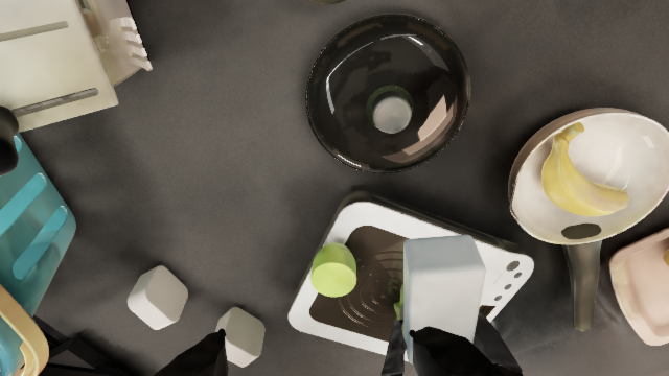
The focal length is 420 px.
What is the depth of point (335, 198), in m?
0.348
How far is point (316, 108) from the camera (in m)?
0.291
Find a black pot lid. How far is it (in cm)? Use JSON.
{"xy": [394, 100], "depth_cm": 27.0}
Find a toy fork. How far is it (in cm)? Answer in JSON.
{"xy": [113, 43], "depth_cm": 21.4}
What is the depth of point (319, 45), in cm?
28.5
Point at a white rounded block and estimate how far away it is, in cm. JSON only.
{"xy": [151, 300], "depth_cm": 35.0}
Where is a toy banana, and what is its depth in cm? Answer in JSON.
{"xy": [577, 192], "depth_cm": 30.6}
